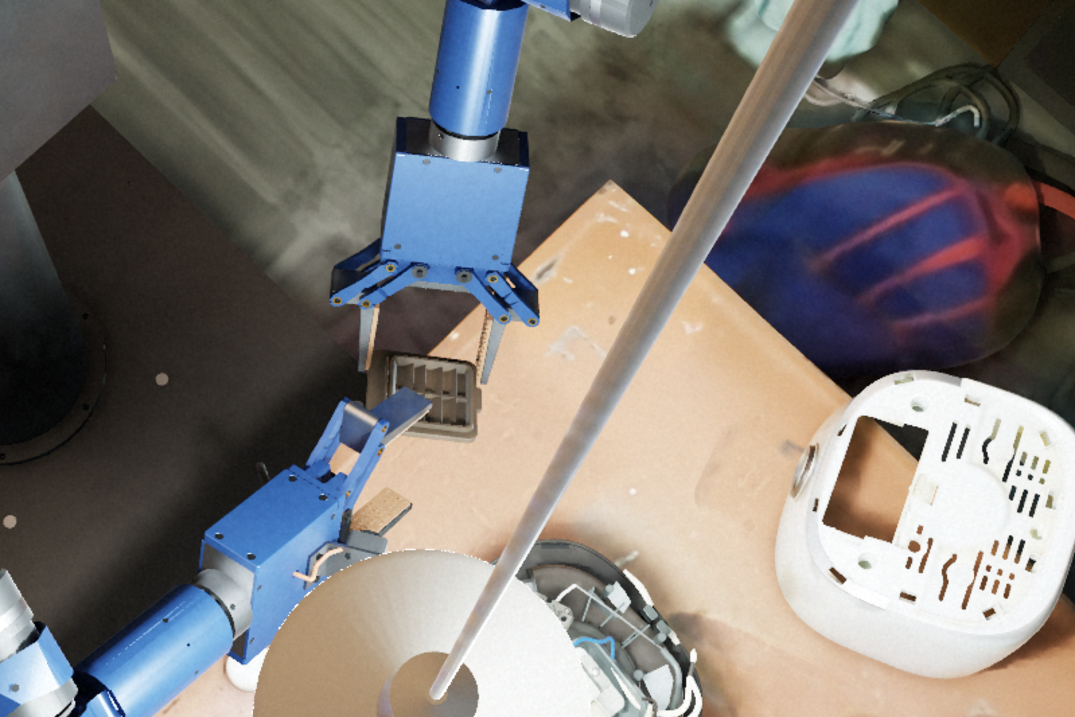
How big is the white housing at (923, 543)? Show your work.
Real size ≈ 23.5 cm
Edge pixels: (884, 663), (978, 381)
Size in the image = √((978 - 884)² + (663 - 381)²) = 297 px
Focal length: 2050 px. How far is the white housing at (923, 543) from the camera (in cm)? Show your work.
Depth = focal length · real size / size in the image = 2050 · 23.5 / 297 = 162.2 cm
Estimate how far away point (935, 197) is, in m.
2.328
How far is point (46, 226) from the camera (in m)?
2.008
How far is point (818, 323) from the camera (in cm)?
229.0
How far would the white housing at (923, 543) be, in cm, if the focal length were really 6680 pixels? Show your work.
Depth = focal length · real size / size in the image = 6680 · 23.5 / 297 = 528.6 cm
